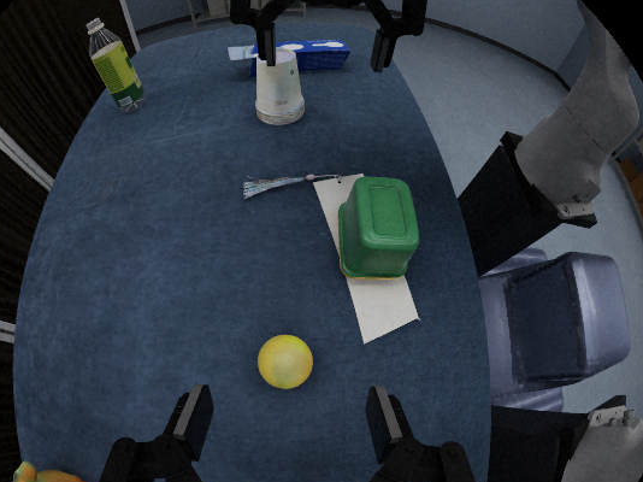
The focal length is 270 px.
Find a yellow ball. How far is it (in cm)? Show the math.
Position in the image: (283, 351)
Opposite edges: (257, 362), (313, 362)
Span in the image = 313 − 257 = 56 px
Real span ≈ 4.8 cm
Distance from the camera = focal length × real span / span in the image = 270 × 4.8 / 56 = 23.1 cm
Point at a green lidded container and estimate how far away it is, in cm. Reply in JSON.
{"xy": [383, 223], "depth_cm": 22.7}
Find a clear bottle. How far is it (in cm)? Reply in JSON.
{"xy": [107, 54], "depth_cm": 27.1}
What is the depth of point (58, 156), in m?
0.577
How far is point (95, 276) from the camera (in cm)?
29.8
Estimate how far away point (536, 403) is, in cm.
52.7
